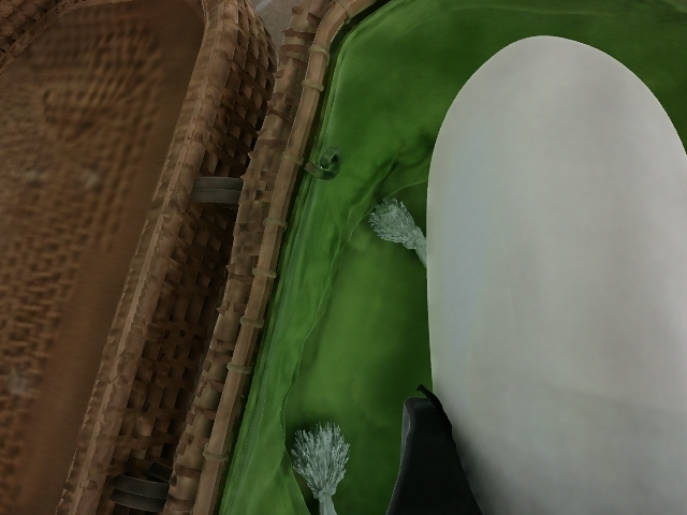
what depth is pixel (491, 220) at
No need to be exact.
4in
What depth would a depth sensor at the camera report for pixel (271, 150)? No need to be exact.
6in
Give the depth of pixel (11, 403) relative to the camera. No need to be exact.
8in
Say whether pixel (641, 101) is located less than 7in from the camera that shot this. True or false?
true
